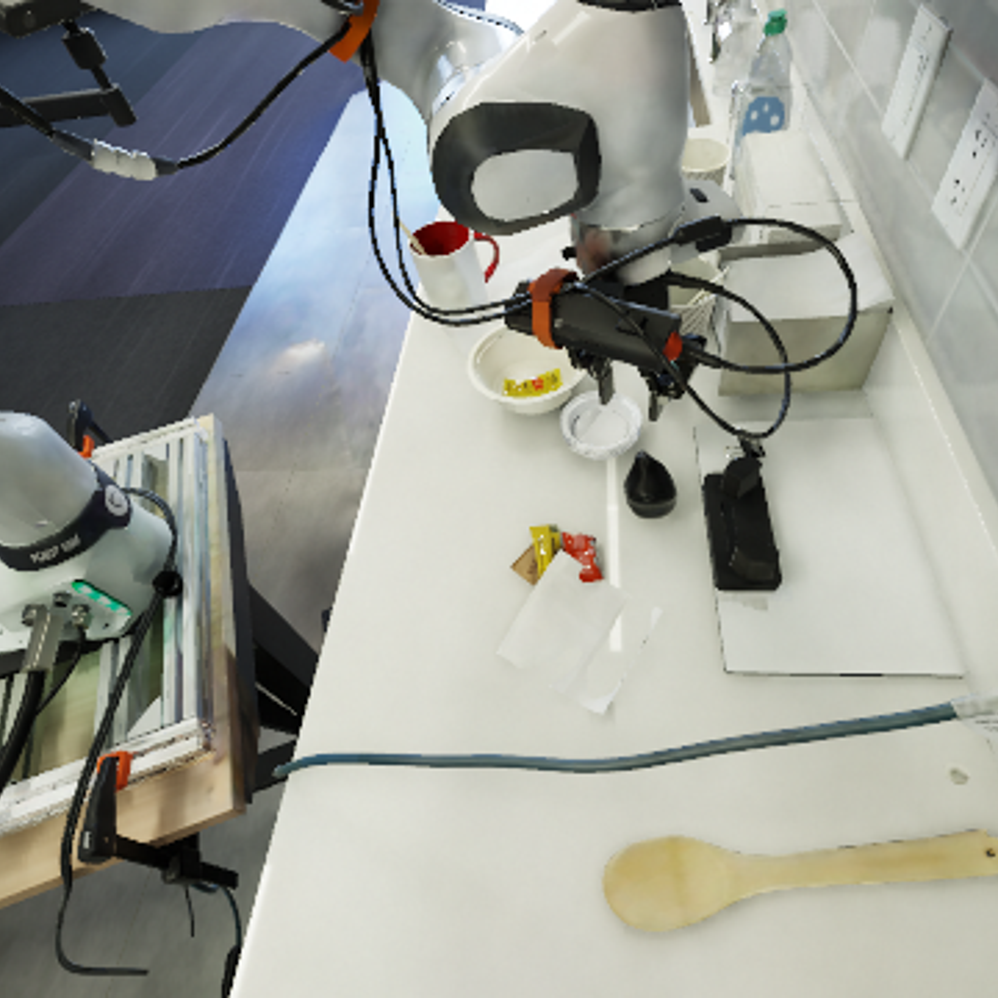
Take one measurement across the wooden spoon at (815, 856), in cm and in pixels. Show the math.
Real span: about 28.7 cm
Opposite edges: (604, 893), (984, 828)
Span in pixels = sqrt((984 - 604)^2 + (893 - 828)^2) = 386 px
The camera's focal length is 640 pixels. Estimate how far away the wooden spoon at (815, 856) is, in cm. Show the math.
Distance from the camera = focal length * real span / span in pixels = 640 * 28.7 / 386 = 47.6 cm
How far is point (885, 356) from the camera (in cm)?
68.7
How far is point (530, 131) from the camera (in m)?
0.384
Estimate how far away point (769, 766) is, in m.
0.522
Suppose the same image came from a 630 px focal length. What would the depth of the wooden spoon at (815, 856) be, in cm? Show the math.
Distance from the camera = focal length * real span / span in pixels = 630 * 28.7 / 386 = 46.8 cm
